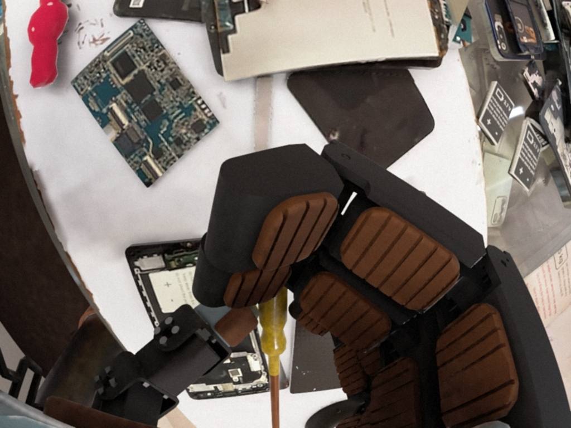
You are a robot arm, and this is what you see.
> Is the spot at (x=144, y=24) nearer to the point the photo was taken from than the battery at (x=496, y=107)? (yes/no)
yes
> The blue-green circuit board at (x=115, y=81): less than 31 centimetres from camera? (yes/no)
yes
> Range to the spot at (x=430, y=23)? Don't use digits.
thirteen centimetres
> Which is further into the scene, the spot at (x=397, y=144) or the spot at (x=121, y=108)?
the spot at (x=397, y=144)
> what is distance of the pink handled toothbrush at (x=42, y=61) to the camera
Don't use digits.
eleven centimetres
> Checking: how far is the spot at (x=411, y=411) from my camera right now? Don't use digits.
five centimetres
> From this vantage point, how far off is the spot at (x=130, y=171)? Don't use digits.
sixteen centimetres
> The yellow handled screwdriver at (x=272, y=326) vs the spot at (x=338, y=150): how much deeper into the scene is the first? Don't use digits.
seven centimetres
